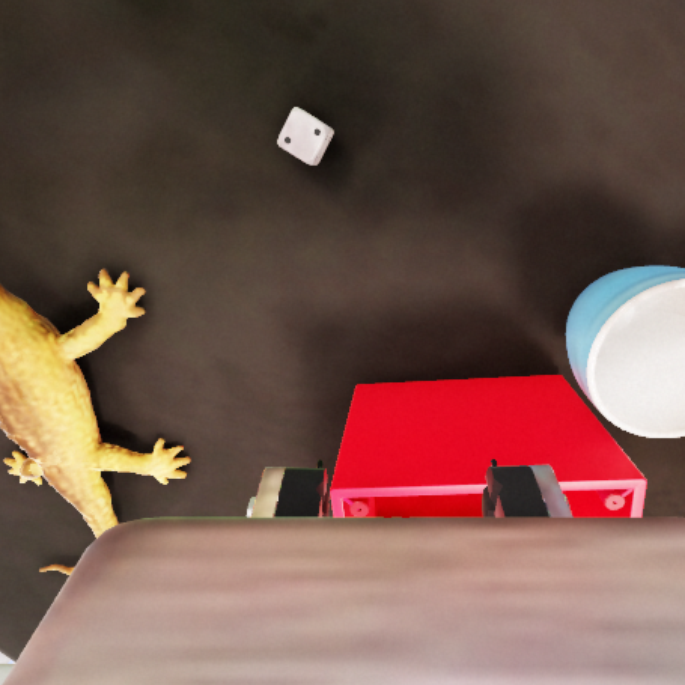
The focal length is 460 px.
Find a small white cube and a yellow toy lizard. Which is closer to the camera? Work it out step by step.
Small white cube: at (292, 137), depth ≈ 17.5 cm
Yellow toy lizard: at (44, 369), depth ≈ 20.0 cm
Compare the depths: 17.5 < 20.0
Closer to the camera: small white cube
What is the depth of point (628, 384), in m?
0.194
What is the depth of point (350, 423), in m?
0.191
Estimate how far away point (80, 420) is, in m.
0.218
